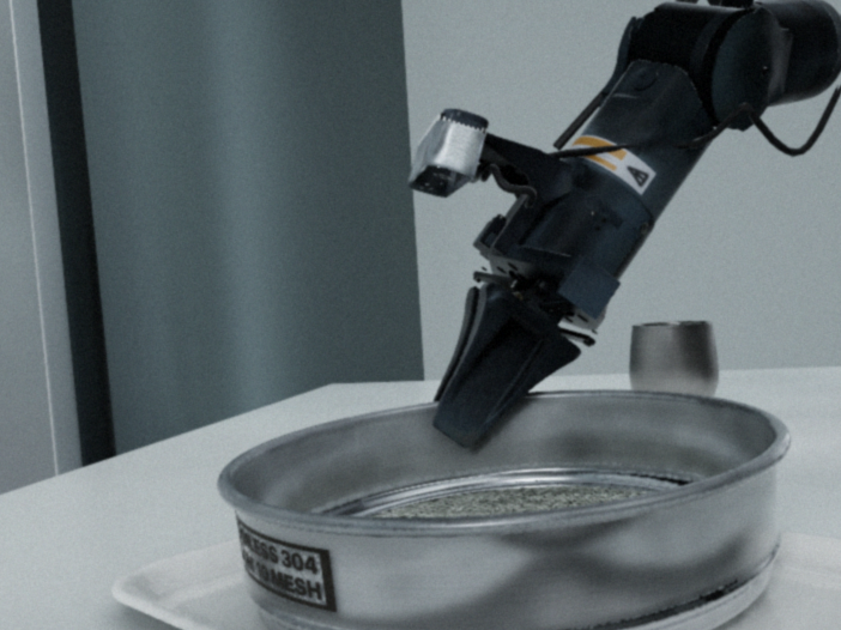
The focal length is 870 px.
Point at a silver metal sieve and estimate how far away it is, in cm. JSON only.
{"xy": [312, 482], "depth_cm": 38.4}
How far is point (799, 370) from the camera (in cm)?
104.2
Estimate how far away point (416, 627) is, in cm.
24.3
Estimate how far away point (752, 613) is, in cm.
28.7
